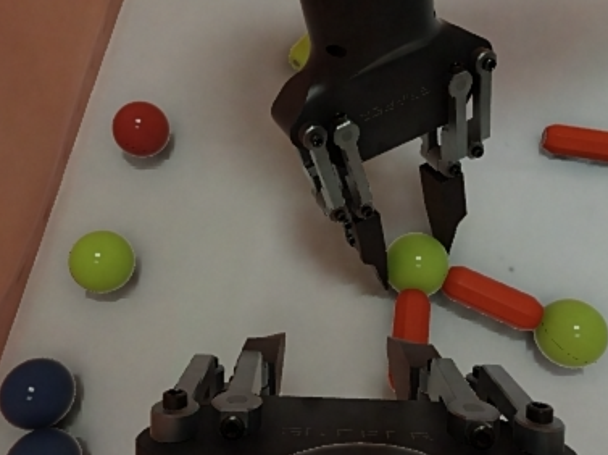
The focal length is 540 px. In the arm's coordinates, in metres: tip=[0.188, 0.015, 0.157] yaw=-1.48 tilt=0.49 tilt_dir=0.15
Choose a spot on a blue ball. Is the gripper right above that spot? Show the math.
Blue ball: pixel (54, 392)
Where the gripper would land: (334, 366)
Error right in the image ~ -0.134 m
Error up in the image ~ -0.021 m
Image right, in the arm's axes = (cos(yaw), sin(yaw)) = (cos(-1.48), sin(-1.48)) = (0.091, -0.996)
Image up, in the arm's axes = (-sin(yaw), cos(yaw)) = (0.996, 0.091)
Move = error right * image right + error up * image up = -0.134 * (0.091, -0.996) + (-0.021) * (0.996, 0.091) = (-0.033, 0.132) m
New position = tip + move = (0.188, 0.015) + (-0.033, 0.132) = (0.155, 0.147) m
Length of the move = sqrt((-0.033)**2 + 0.132**2) = 0.136 m
Lined up (within 0.02 m)? 0.136 >= 0.02, so no
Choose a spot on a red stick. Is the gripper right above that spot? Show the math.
Red stick: pixel (491, 302)
Where the gripper would land: (334, 366)
Error right in the image ~ 0.078 m
Error up in the image ~ 0.029 m
Image right, in the arm's axes = (cos(yaw), sin(yaw)) = (cos(-1.48), sin(-1.48)) = (0.091, -0.996)
Image up, in the arm's axes = (-sin(yaw), cos(yaw)) = (0.996, 0.091)
Move = error right * image right + error up * image up = 0.078 * (0.091, -0.996) + 0.029 * (0.996, 0.091) = (0.036, -0.075) m
New position = tip + move = (0.188, 0.015) + (0.036, -0.075) = (0.224, -0.060) m
Length of the move = sqrt(0.036**2 + (-0.075)**2) = 0.083 m
Lined up (within 0.02 m)? 0.083 >= 0.02, so no
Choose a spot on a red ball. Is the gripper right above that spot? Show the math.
Red ball: pixel (142, 141)
Where the gripper would land: (334, 366)
Error right in the image ~ -0.116 m
Error up in the image ~ 0.123 m
Image right, in the arm's axes = (cos(yaw), sin(yaw)) = (cos(-1.48), sin(-1.48)) = (0.091, -0.996)
Image up, in the arm's axes = (-sin(yaw), cos(yaw)) = (0.996, 0.091)
Move = error right * image right + error up * image up = -0.116 * (0.091, -0.996) + 0.123 * (0.996, 0.091) = (0.112, 0.127) m
New position = tip + move = (0.188, 0.015) + (0.112, 0.127) = (0.300, 0.142) m
Length of the move = sqrt(0.112**2 + 0.127**2) = 0.169 m
Lined up (within 0.02 m)? 0.169 >= 0.02, so no
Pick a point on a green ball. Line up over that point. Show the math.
Green ball: pixel (100, 255)
Where the gripper would land: (334, 366)
Error right in the image ~ -0.123 m
Error up in the image ~ 0.047 m
Image right, in the arm's axes = (cos(yaw), sin(yaw)) = (cos(-1.48), sin(-1.48)) = (0.091, -0.996)
Image up, in the arm's axes = (-sin(yaw), cos(yaw)) = (0.996, 0.091)
Move = error right * image right + error up * image up = -0.123 * (0.091, -0.996) + 0.047 * (0.996, 0.091) = (0.036, 0.127) m
New position = tip + move = (0.188, 0.015) + (0.036, 0.127) = (0.224, 0.142) m
Length of the move = sqrt(0.036**2 + 0.127**2) = 0.132 m
Lined up to begin with (within 0.02 m)? 0.132 >= 0.02, so no
